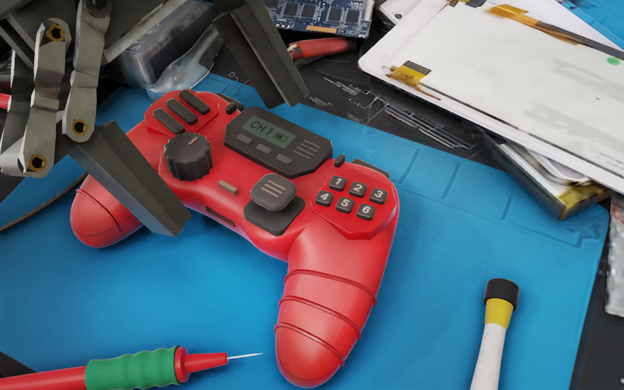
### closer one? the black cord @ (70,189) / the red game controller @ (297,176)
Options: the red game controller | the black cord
the red game controller

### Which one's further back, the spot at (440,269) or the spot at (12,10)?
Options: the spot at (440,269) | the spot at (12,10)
the spot at (440,269)

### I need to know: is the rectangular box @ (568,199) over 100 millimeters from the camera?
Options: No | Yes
Yes

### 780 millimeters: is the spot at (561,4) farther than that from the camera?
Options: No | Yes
No

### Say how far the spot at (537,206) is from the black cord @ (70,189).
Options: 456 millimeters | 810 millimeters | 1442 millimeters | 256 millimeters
256 millimeters

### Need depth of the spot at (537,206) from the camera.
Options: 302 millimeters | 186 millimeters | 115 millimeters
302 millimeters

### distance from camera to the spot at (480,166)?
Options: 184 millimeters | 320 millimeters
320 millimeters

